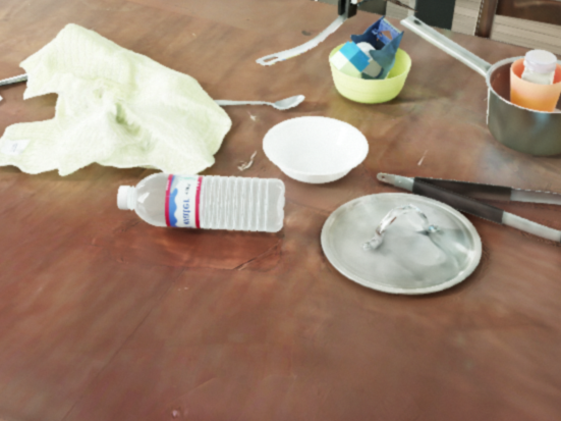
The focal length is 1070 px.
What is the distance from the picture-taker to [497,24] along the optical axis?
11.131 feet

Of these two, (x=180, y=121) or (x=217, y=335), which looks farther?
(x=180, y=121)

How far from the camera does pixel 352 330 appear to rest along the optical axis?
115.8 centimetres

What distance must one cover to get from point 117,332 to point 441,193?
444mm

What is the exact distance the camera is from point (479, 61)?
1.481 metres

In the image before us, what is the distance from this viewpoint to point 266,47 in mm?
1668

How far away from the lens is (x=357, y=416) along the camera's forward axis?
1.059m

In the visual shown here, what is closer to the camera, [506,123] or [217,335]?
[217,335]

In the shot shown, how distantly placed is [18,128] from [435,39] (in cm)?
58.5

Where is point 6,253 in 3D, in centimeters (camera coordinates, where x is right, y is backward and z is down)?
(-31.5, -125.5, 4.9)

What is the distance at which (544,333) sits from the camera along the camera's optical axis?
3.796 ft

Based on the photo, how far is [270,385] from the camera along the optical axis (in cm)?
109.1

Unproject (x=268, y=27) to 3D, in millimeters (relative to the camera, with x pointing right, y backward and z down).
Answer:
(-19, -1723, -295)

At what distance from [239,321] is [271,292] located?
0.060m

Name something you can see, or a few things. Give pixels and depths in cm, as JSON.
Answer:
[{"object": "metal pot lid", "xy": [419, 243], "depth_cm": 126.2}, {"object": "metal saucepan", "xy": [554, 129], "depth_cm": 139.6}, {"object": "clear water bottle", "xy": [220, 194], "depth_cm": 125.6}, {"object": "light green cloth", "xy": [133, 125], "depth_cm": 142.8}]

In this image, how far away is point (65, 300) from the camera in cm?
119.2

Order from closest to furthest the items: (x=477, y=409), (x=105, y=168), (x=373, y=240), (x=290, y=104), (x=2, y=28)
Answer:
(x=477, y=409)
(x=373, y=240)
(x=105, y=168)
(x=290, y=104)
(x=2, y=28)

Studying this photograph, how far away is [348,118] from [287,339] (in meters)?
0.458
